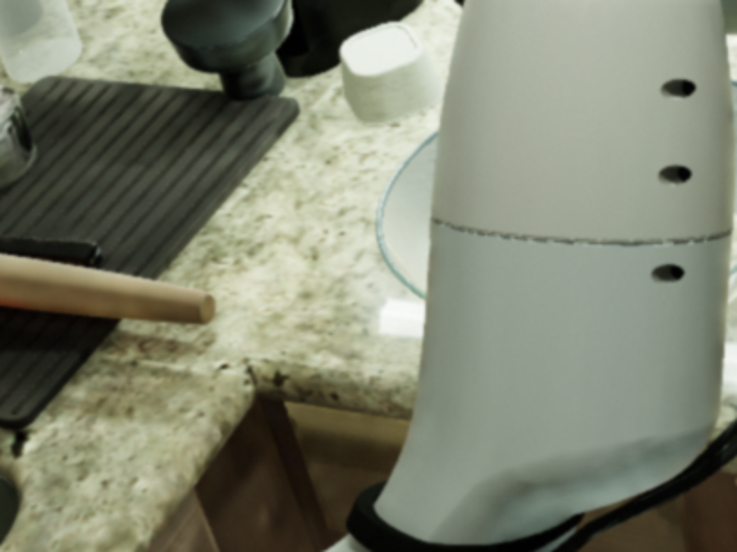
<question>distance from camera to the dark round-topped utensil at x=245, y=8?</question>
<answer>1.79 meters</answer>
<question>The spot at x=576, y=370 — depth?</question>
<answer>0.76 meters</answer>
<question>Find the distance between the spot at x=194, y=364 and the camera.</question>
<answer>1.59 meters</answer>
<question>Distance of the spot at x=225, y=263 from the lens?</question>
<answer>1.68 meters</answer>
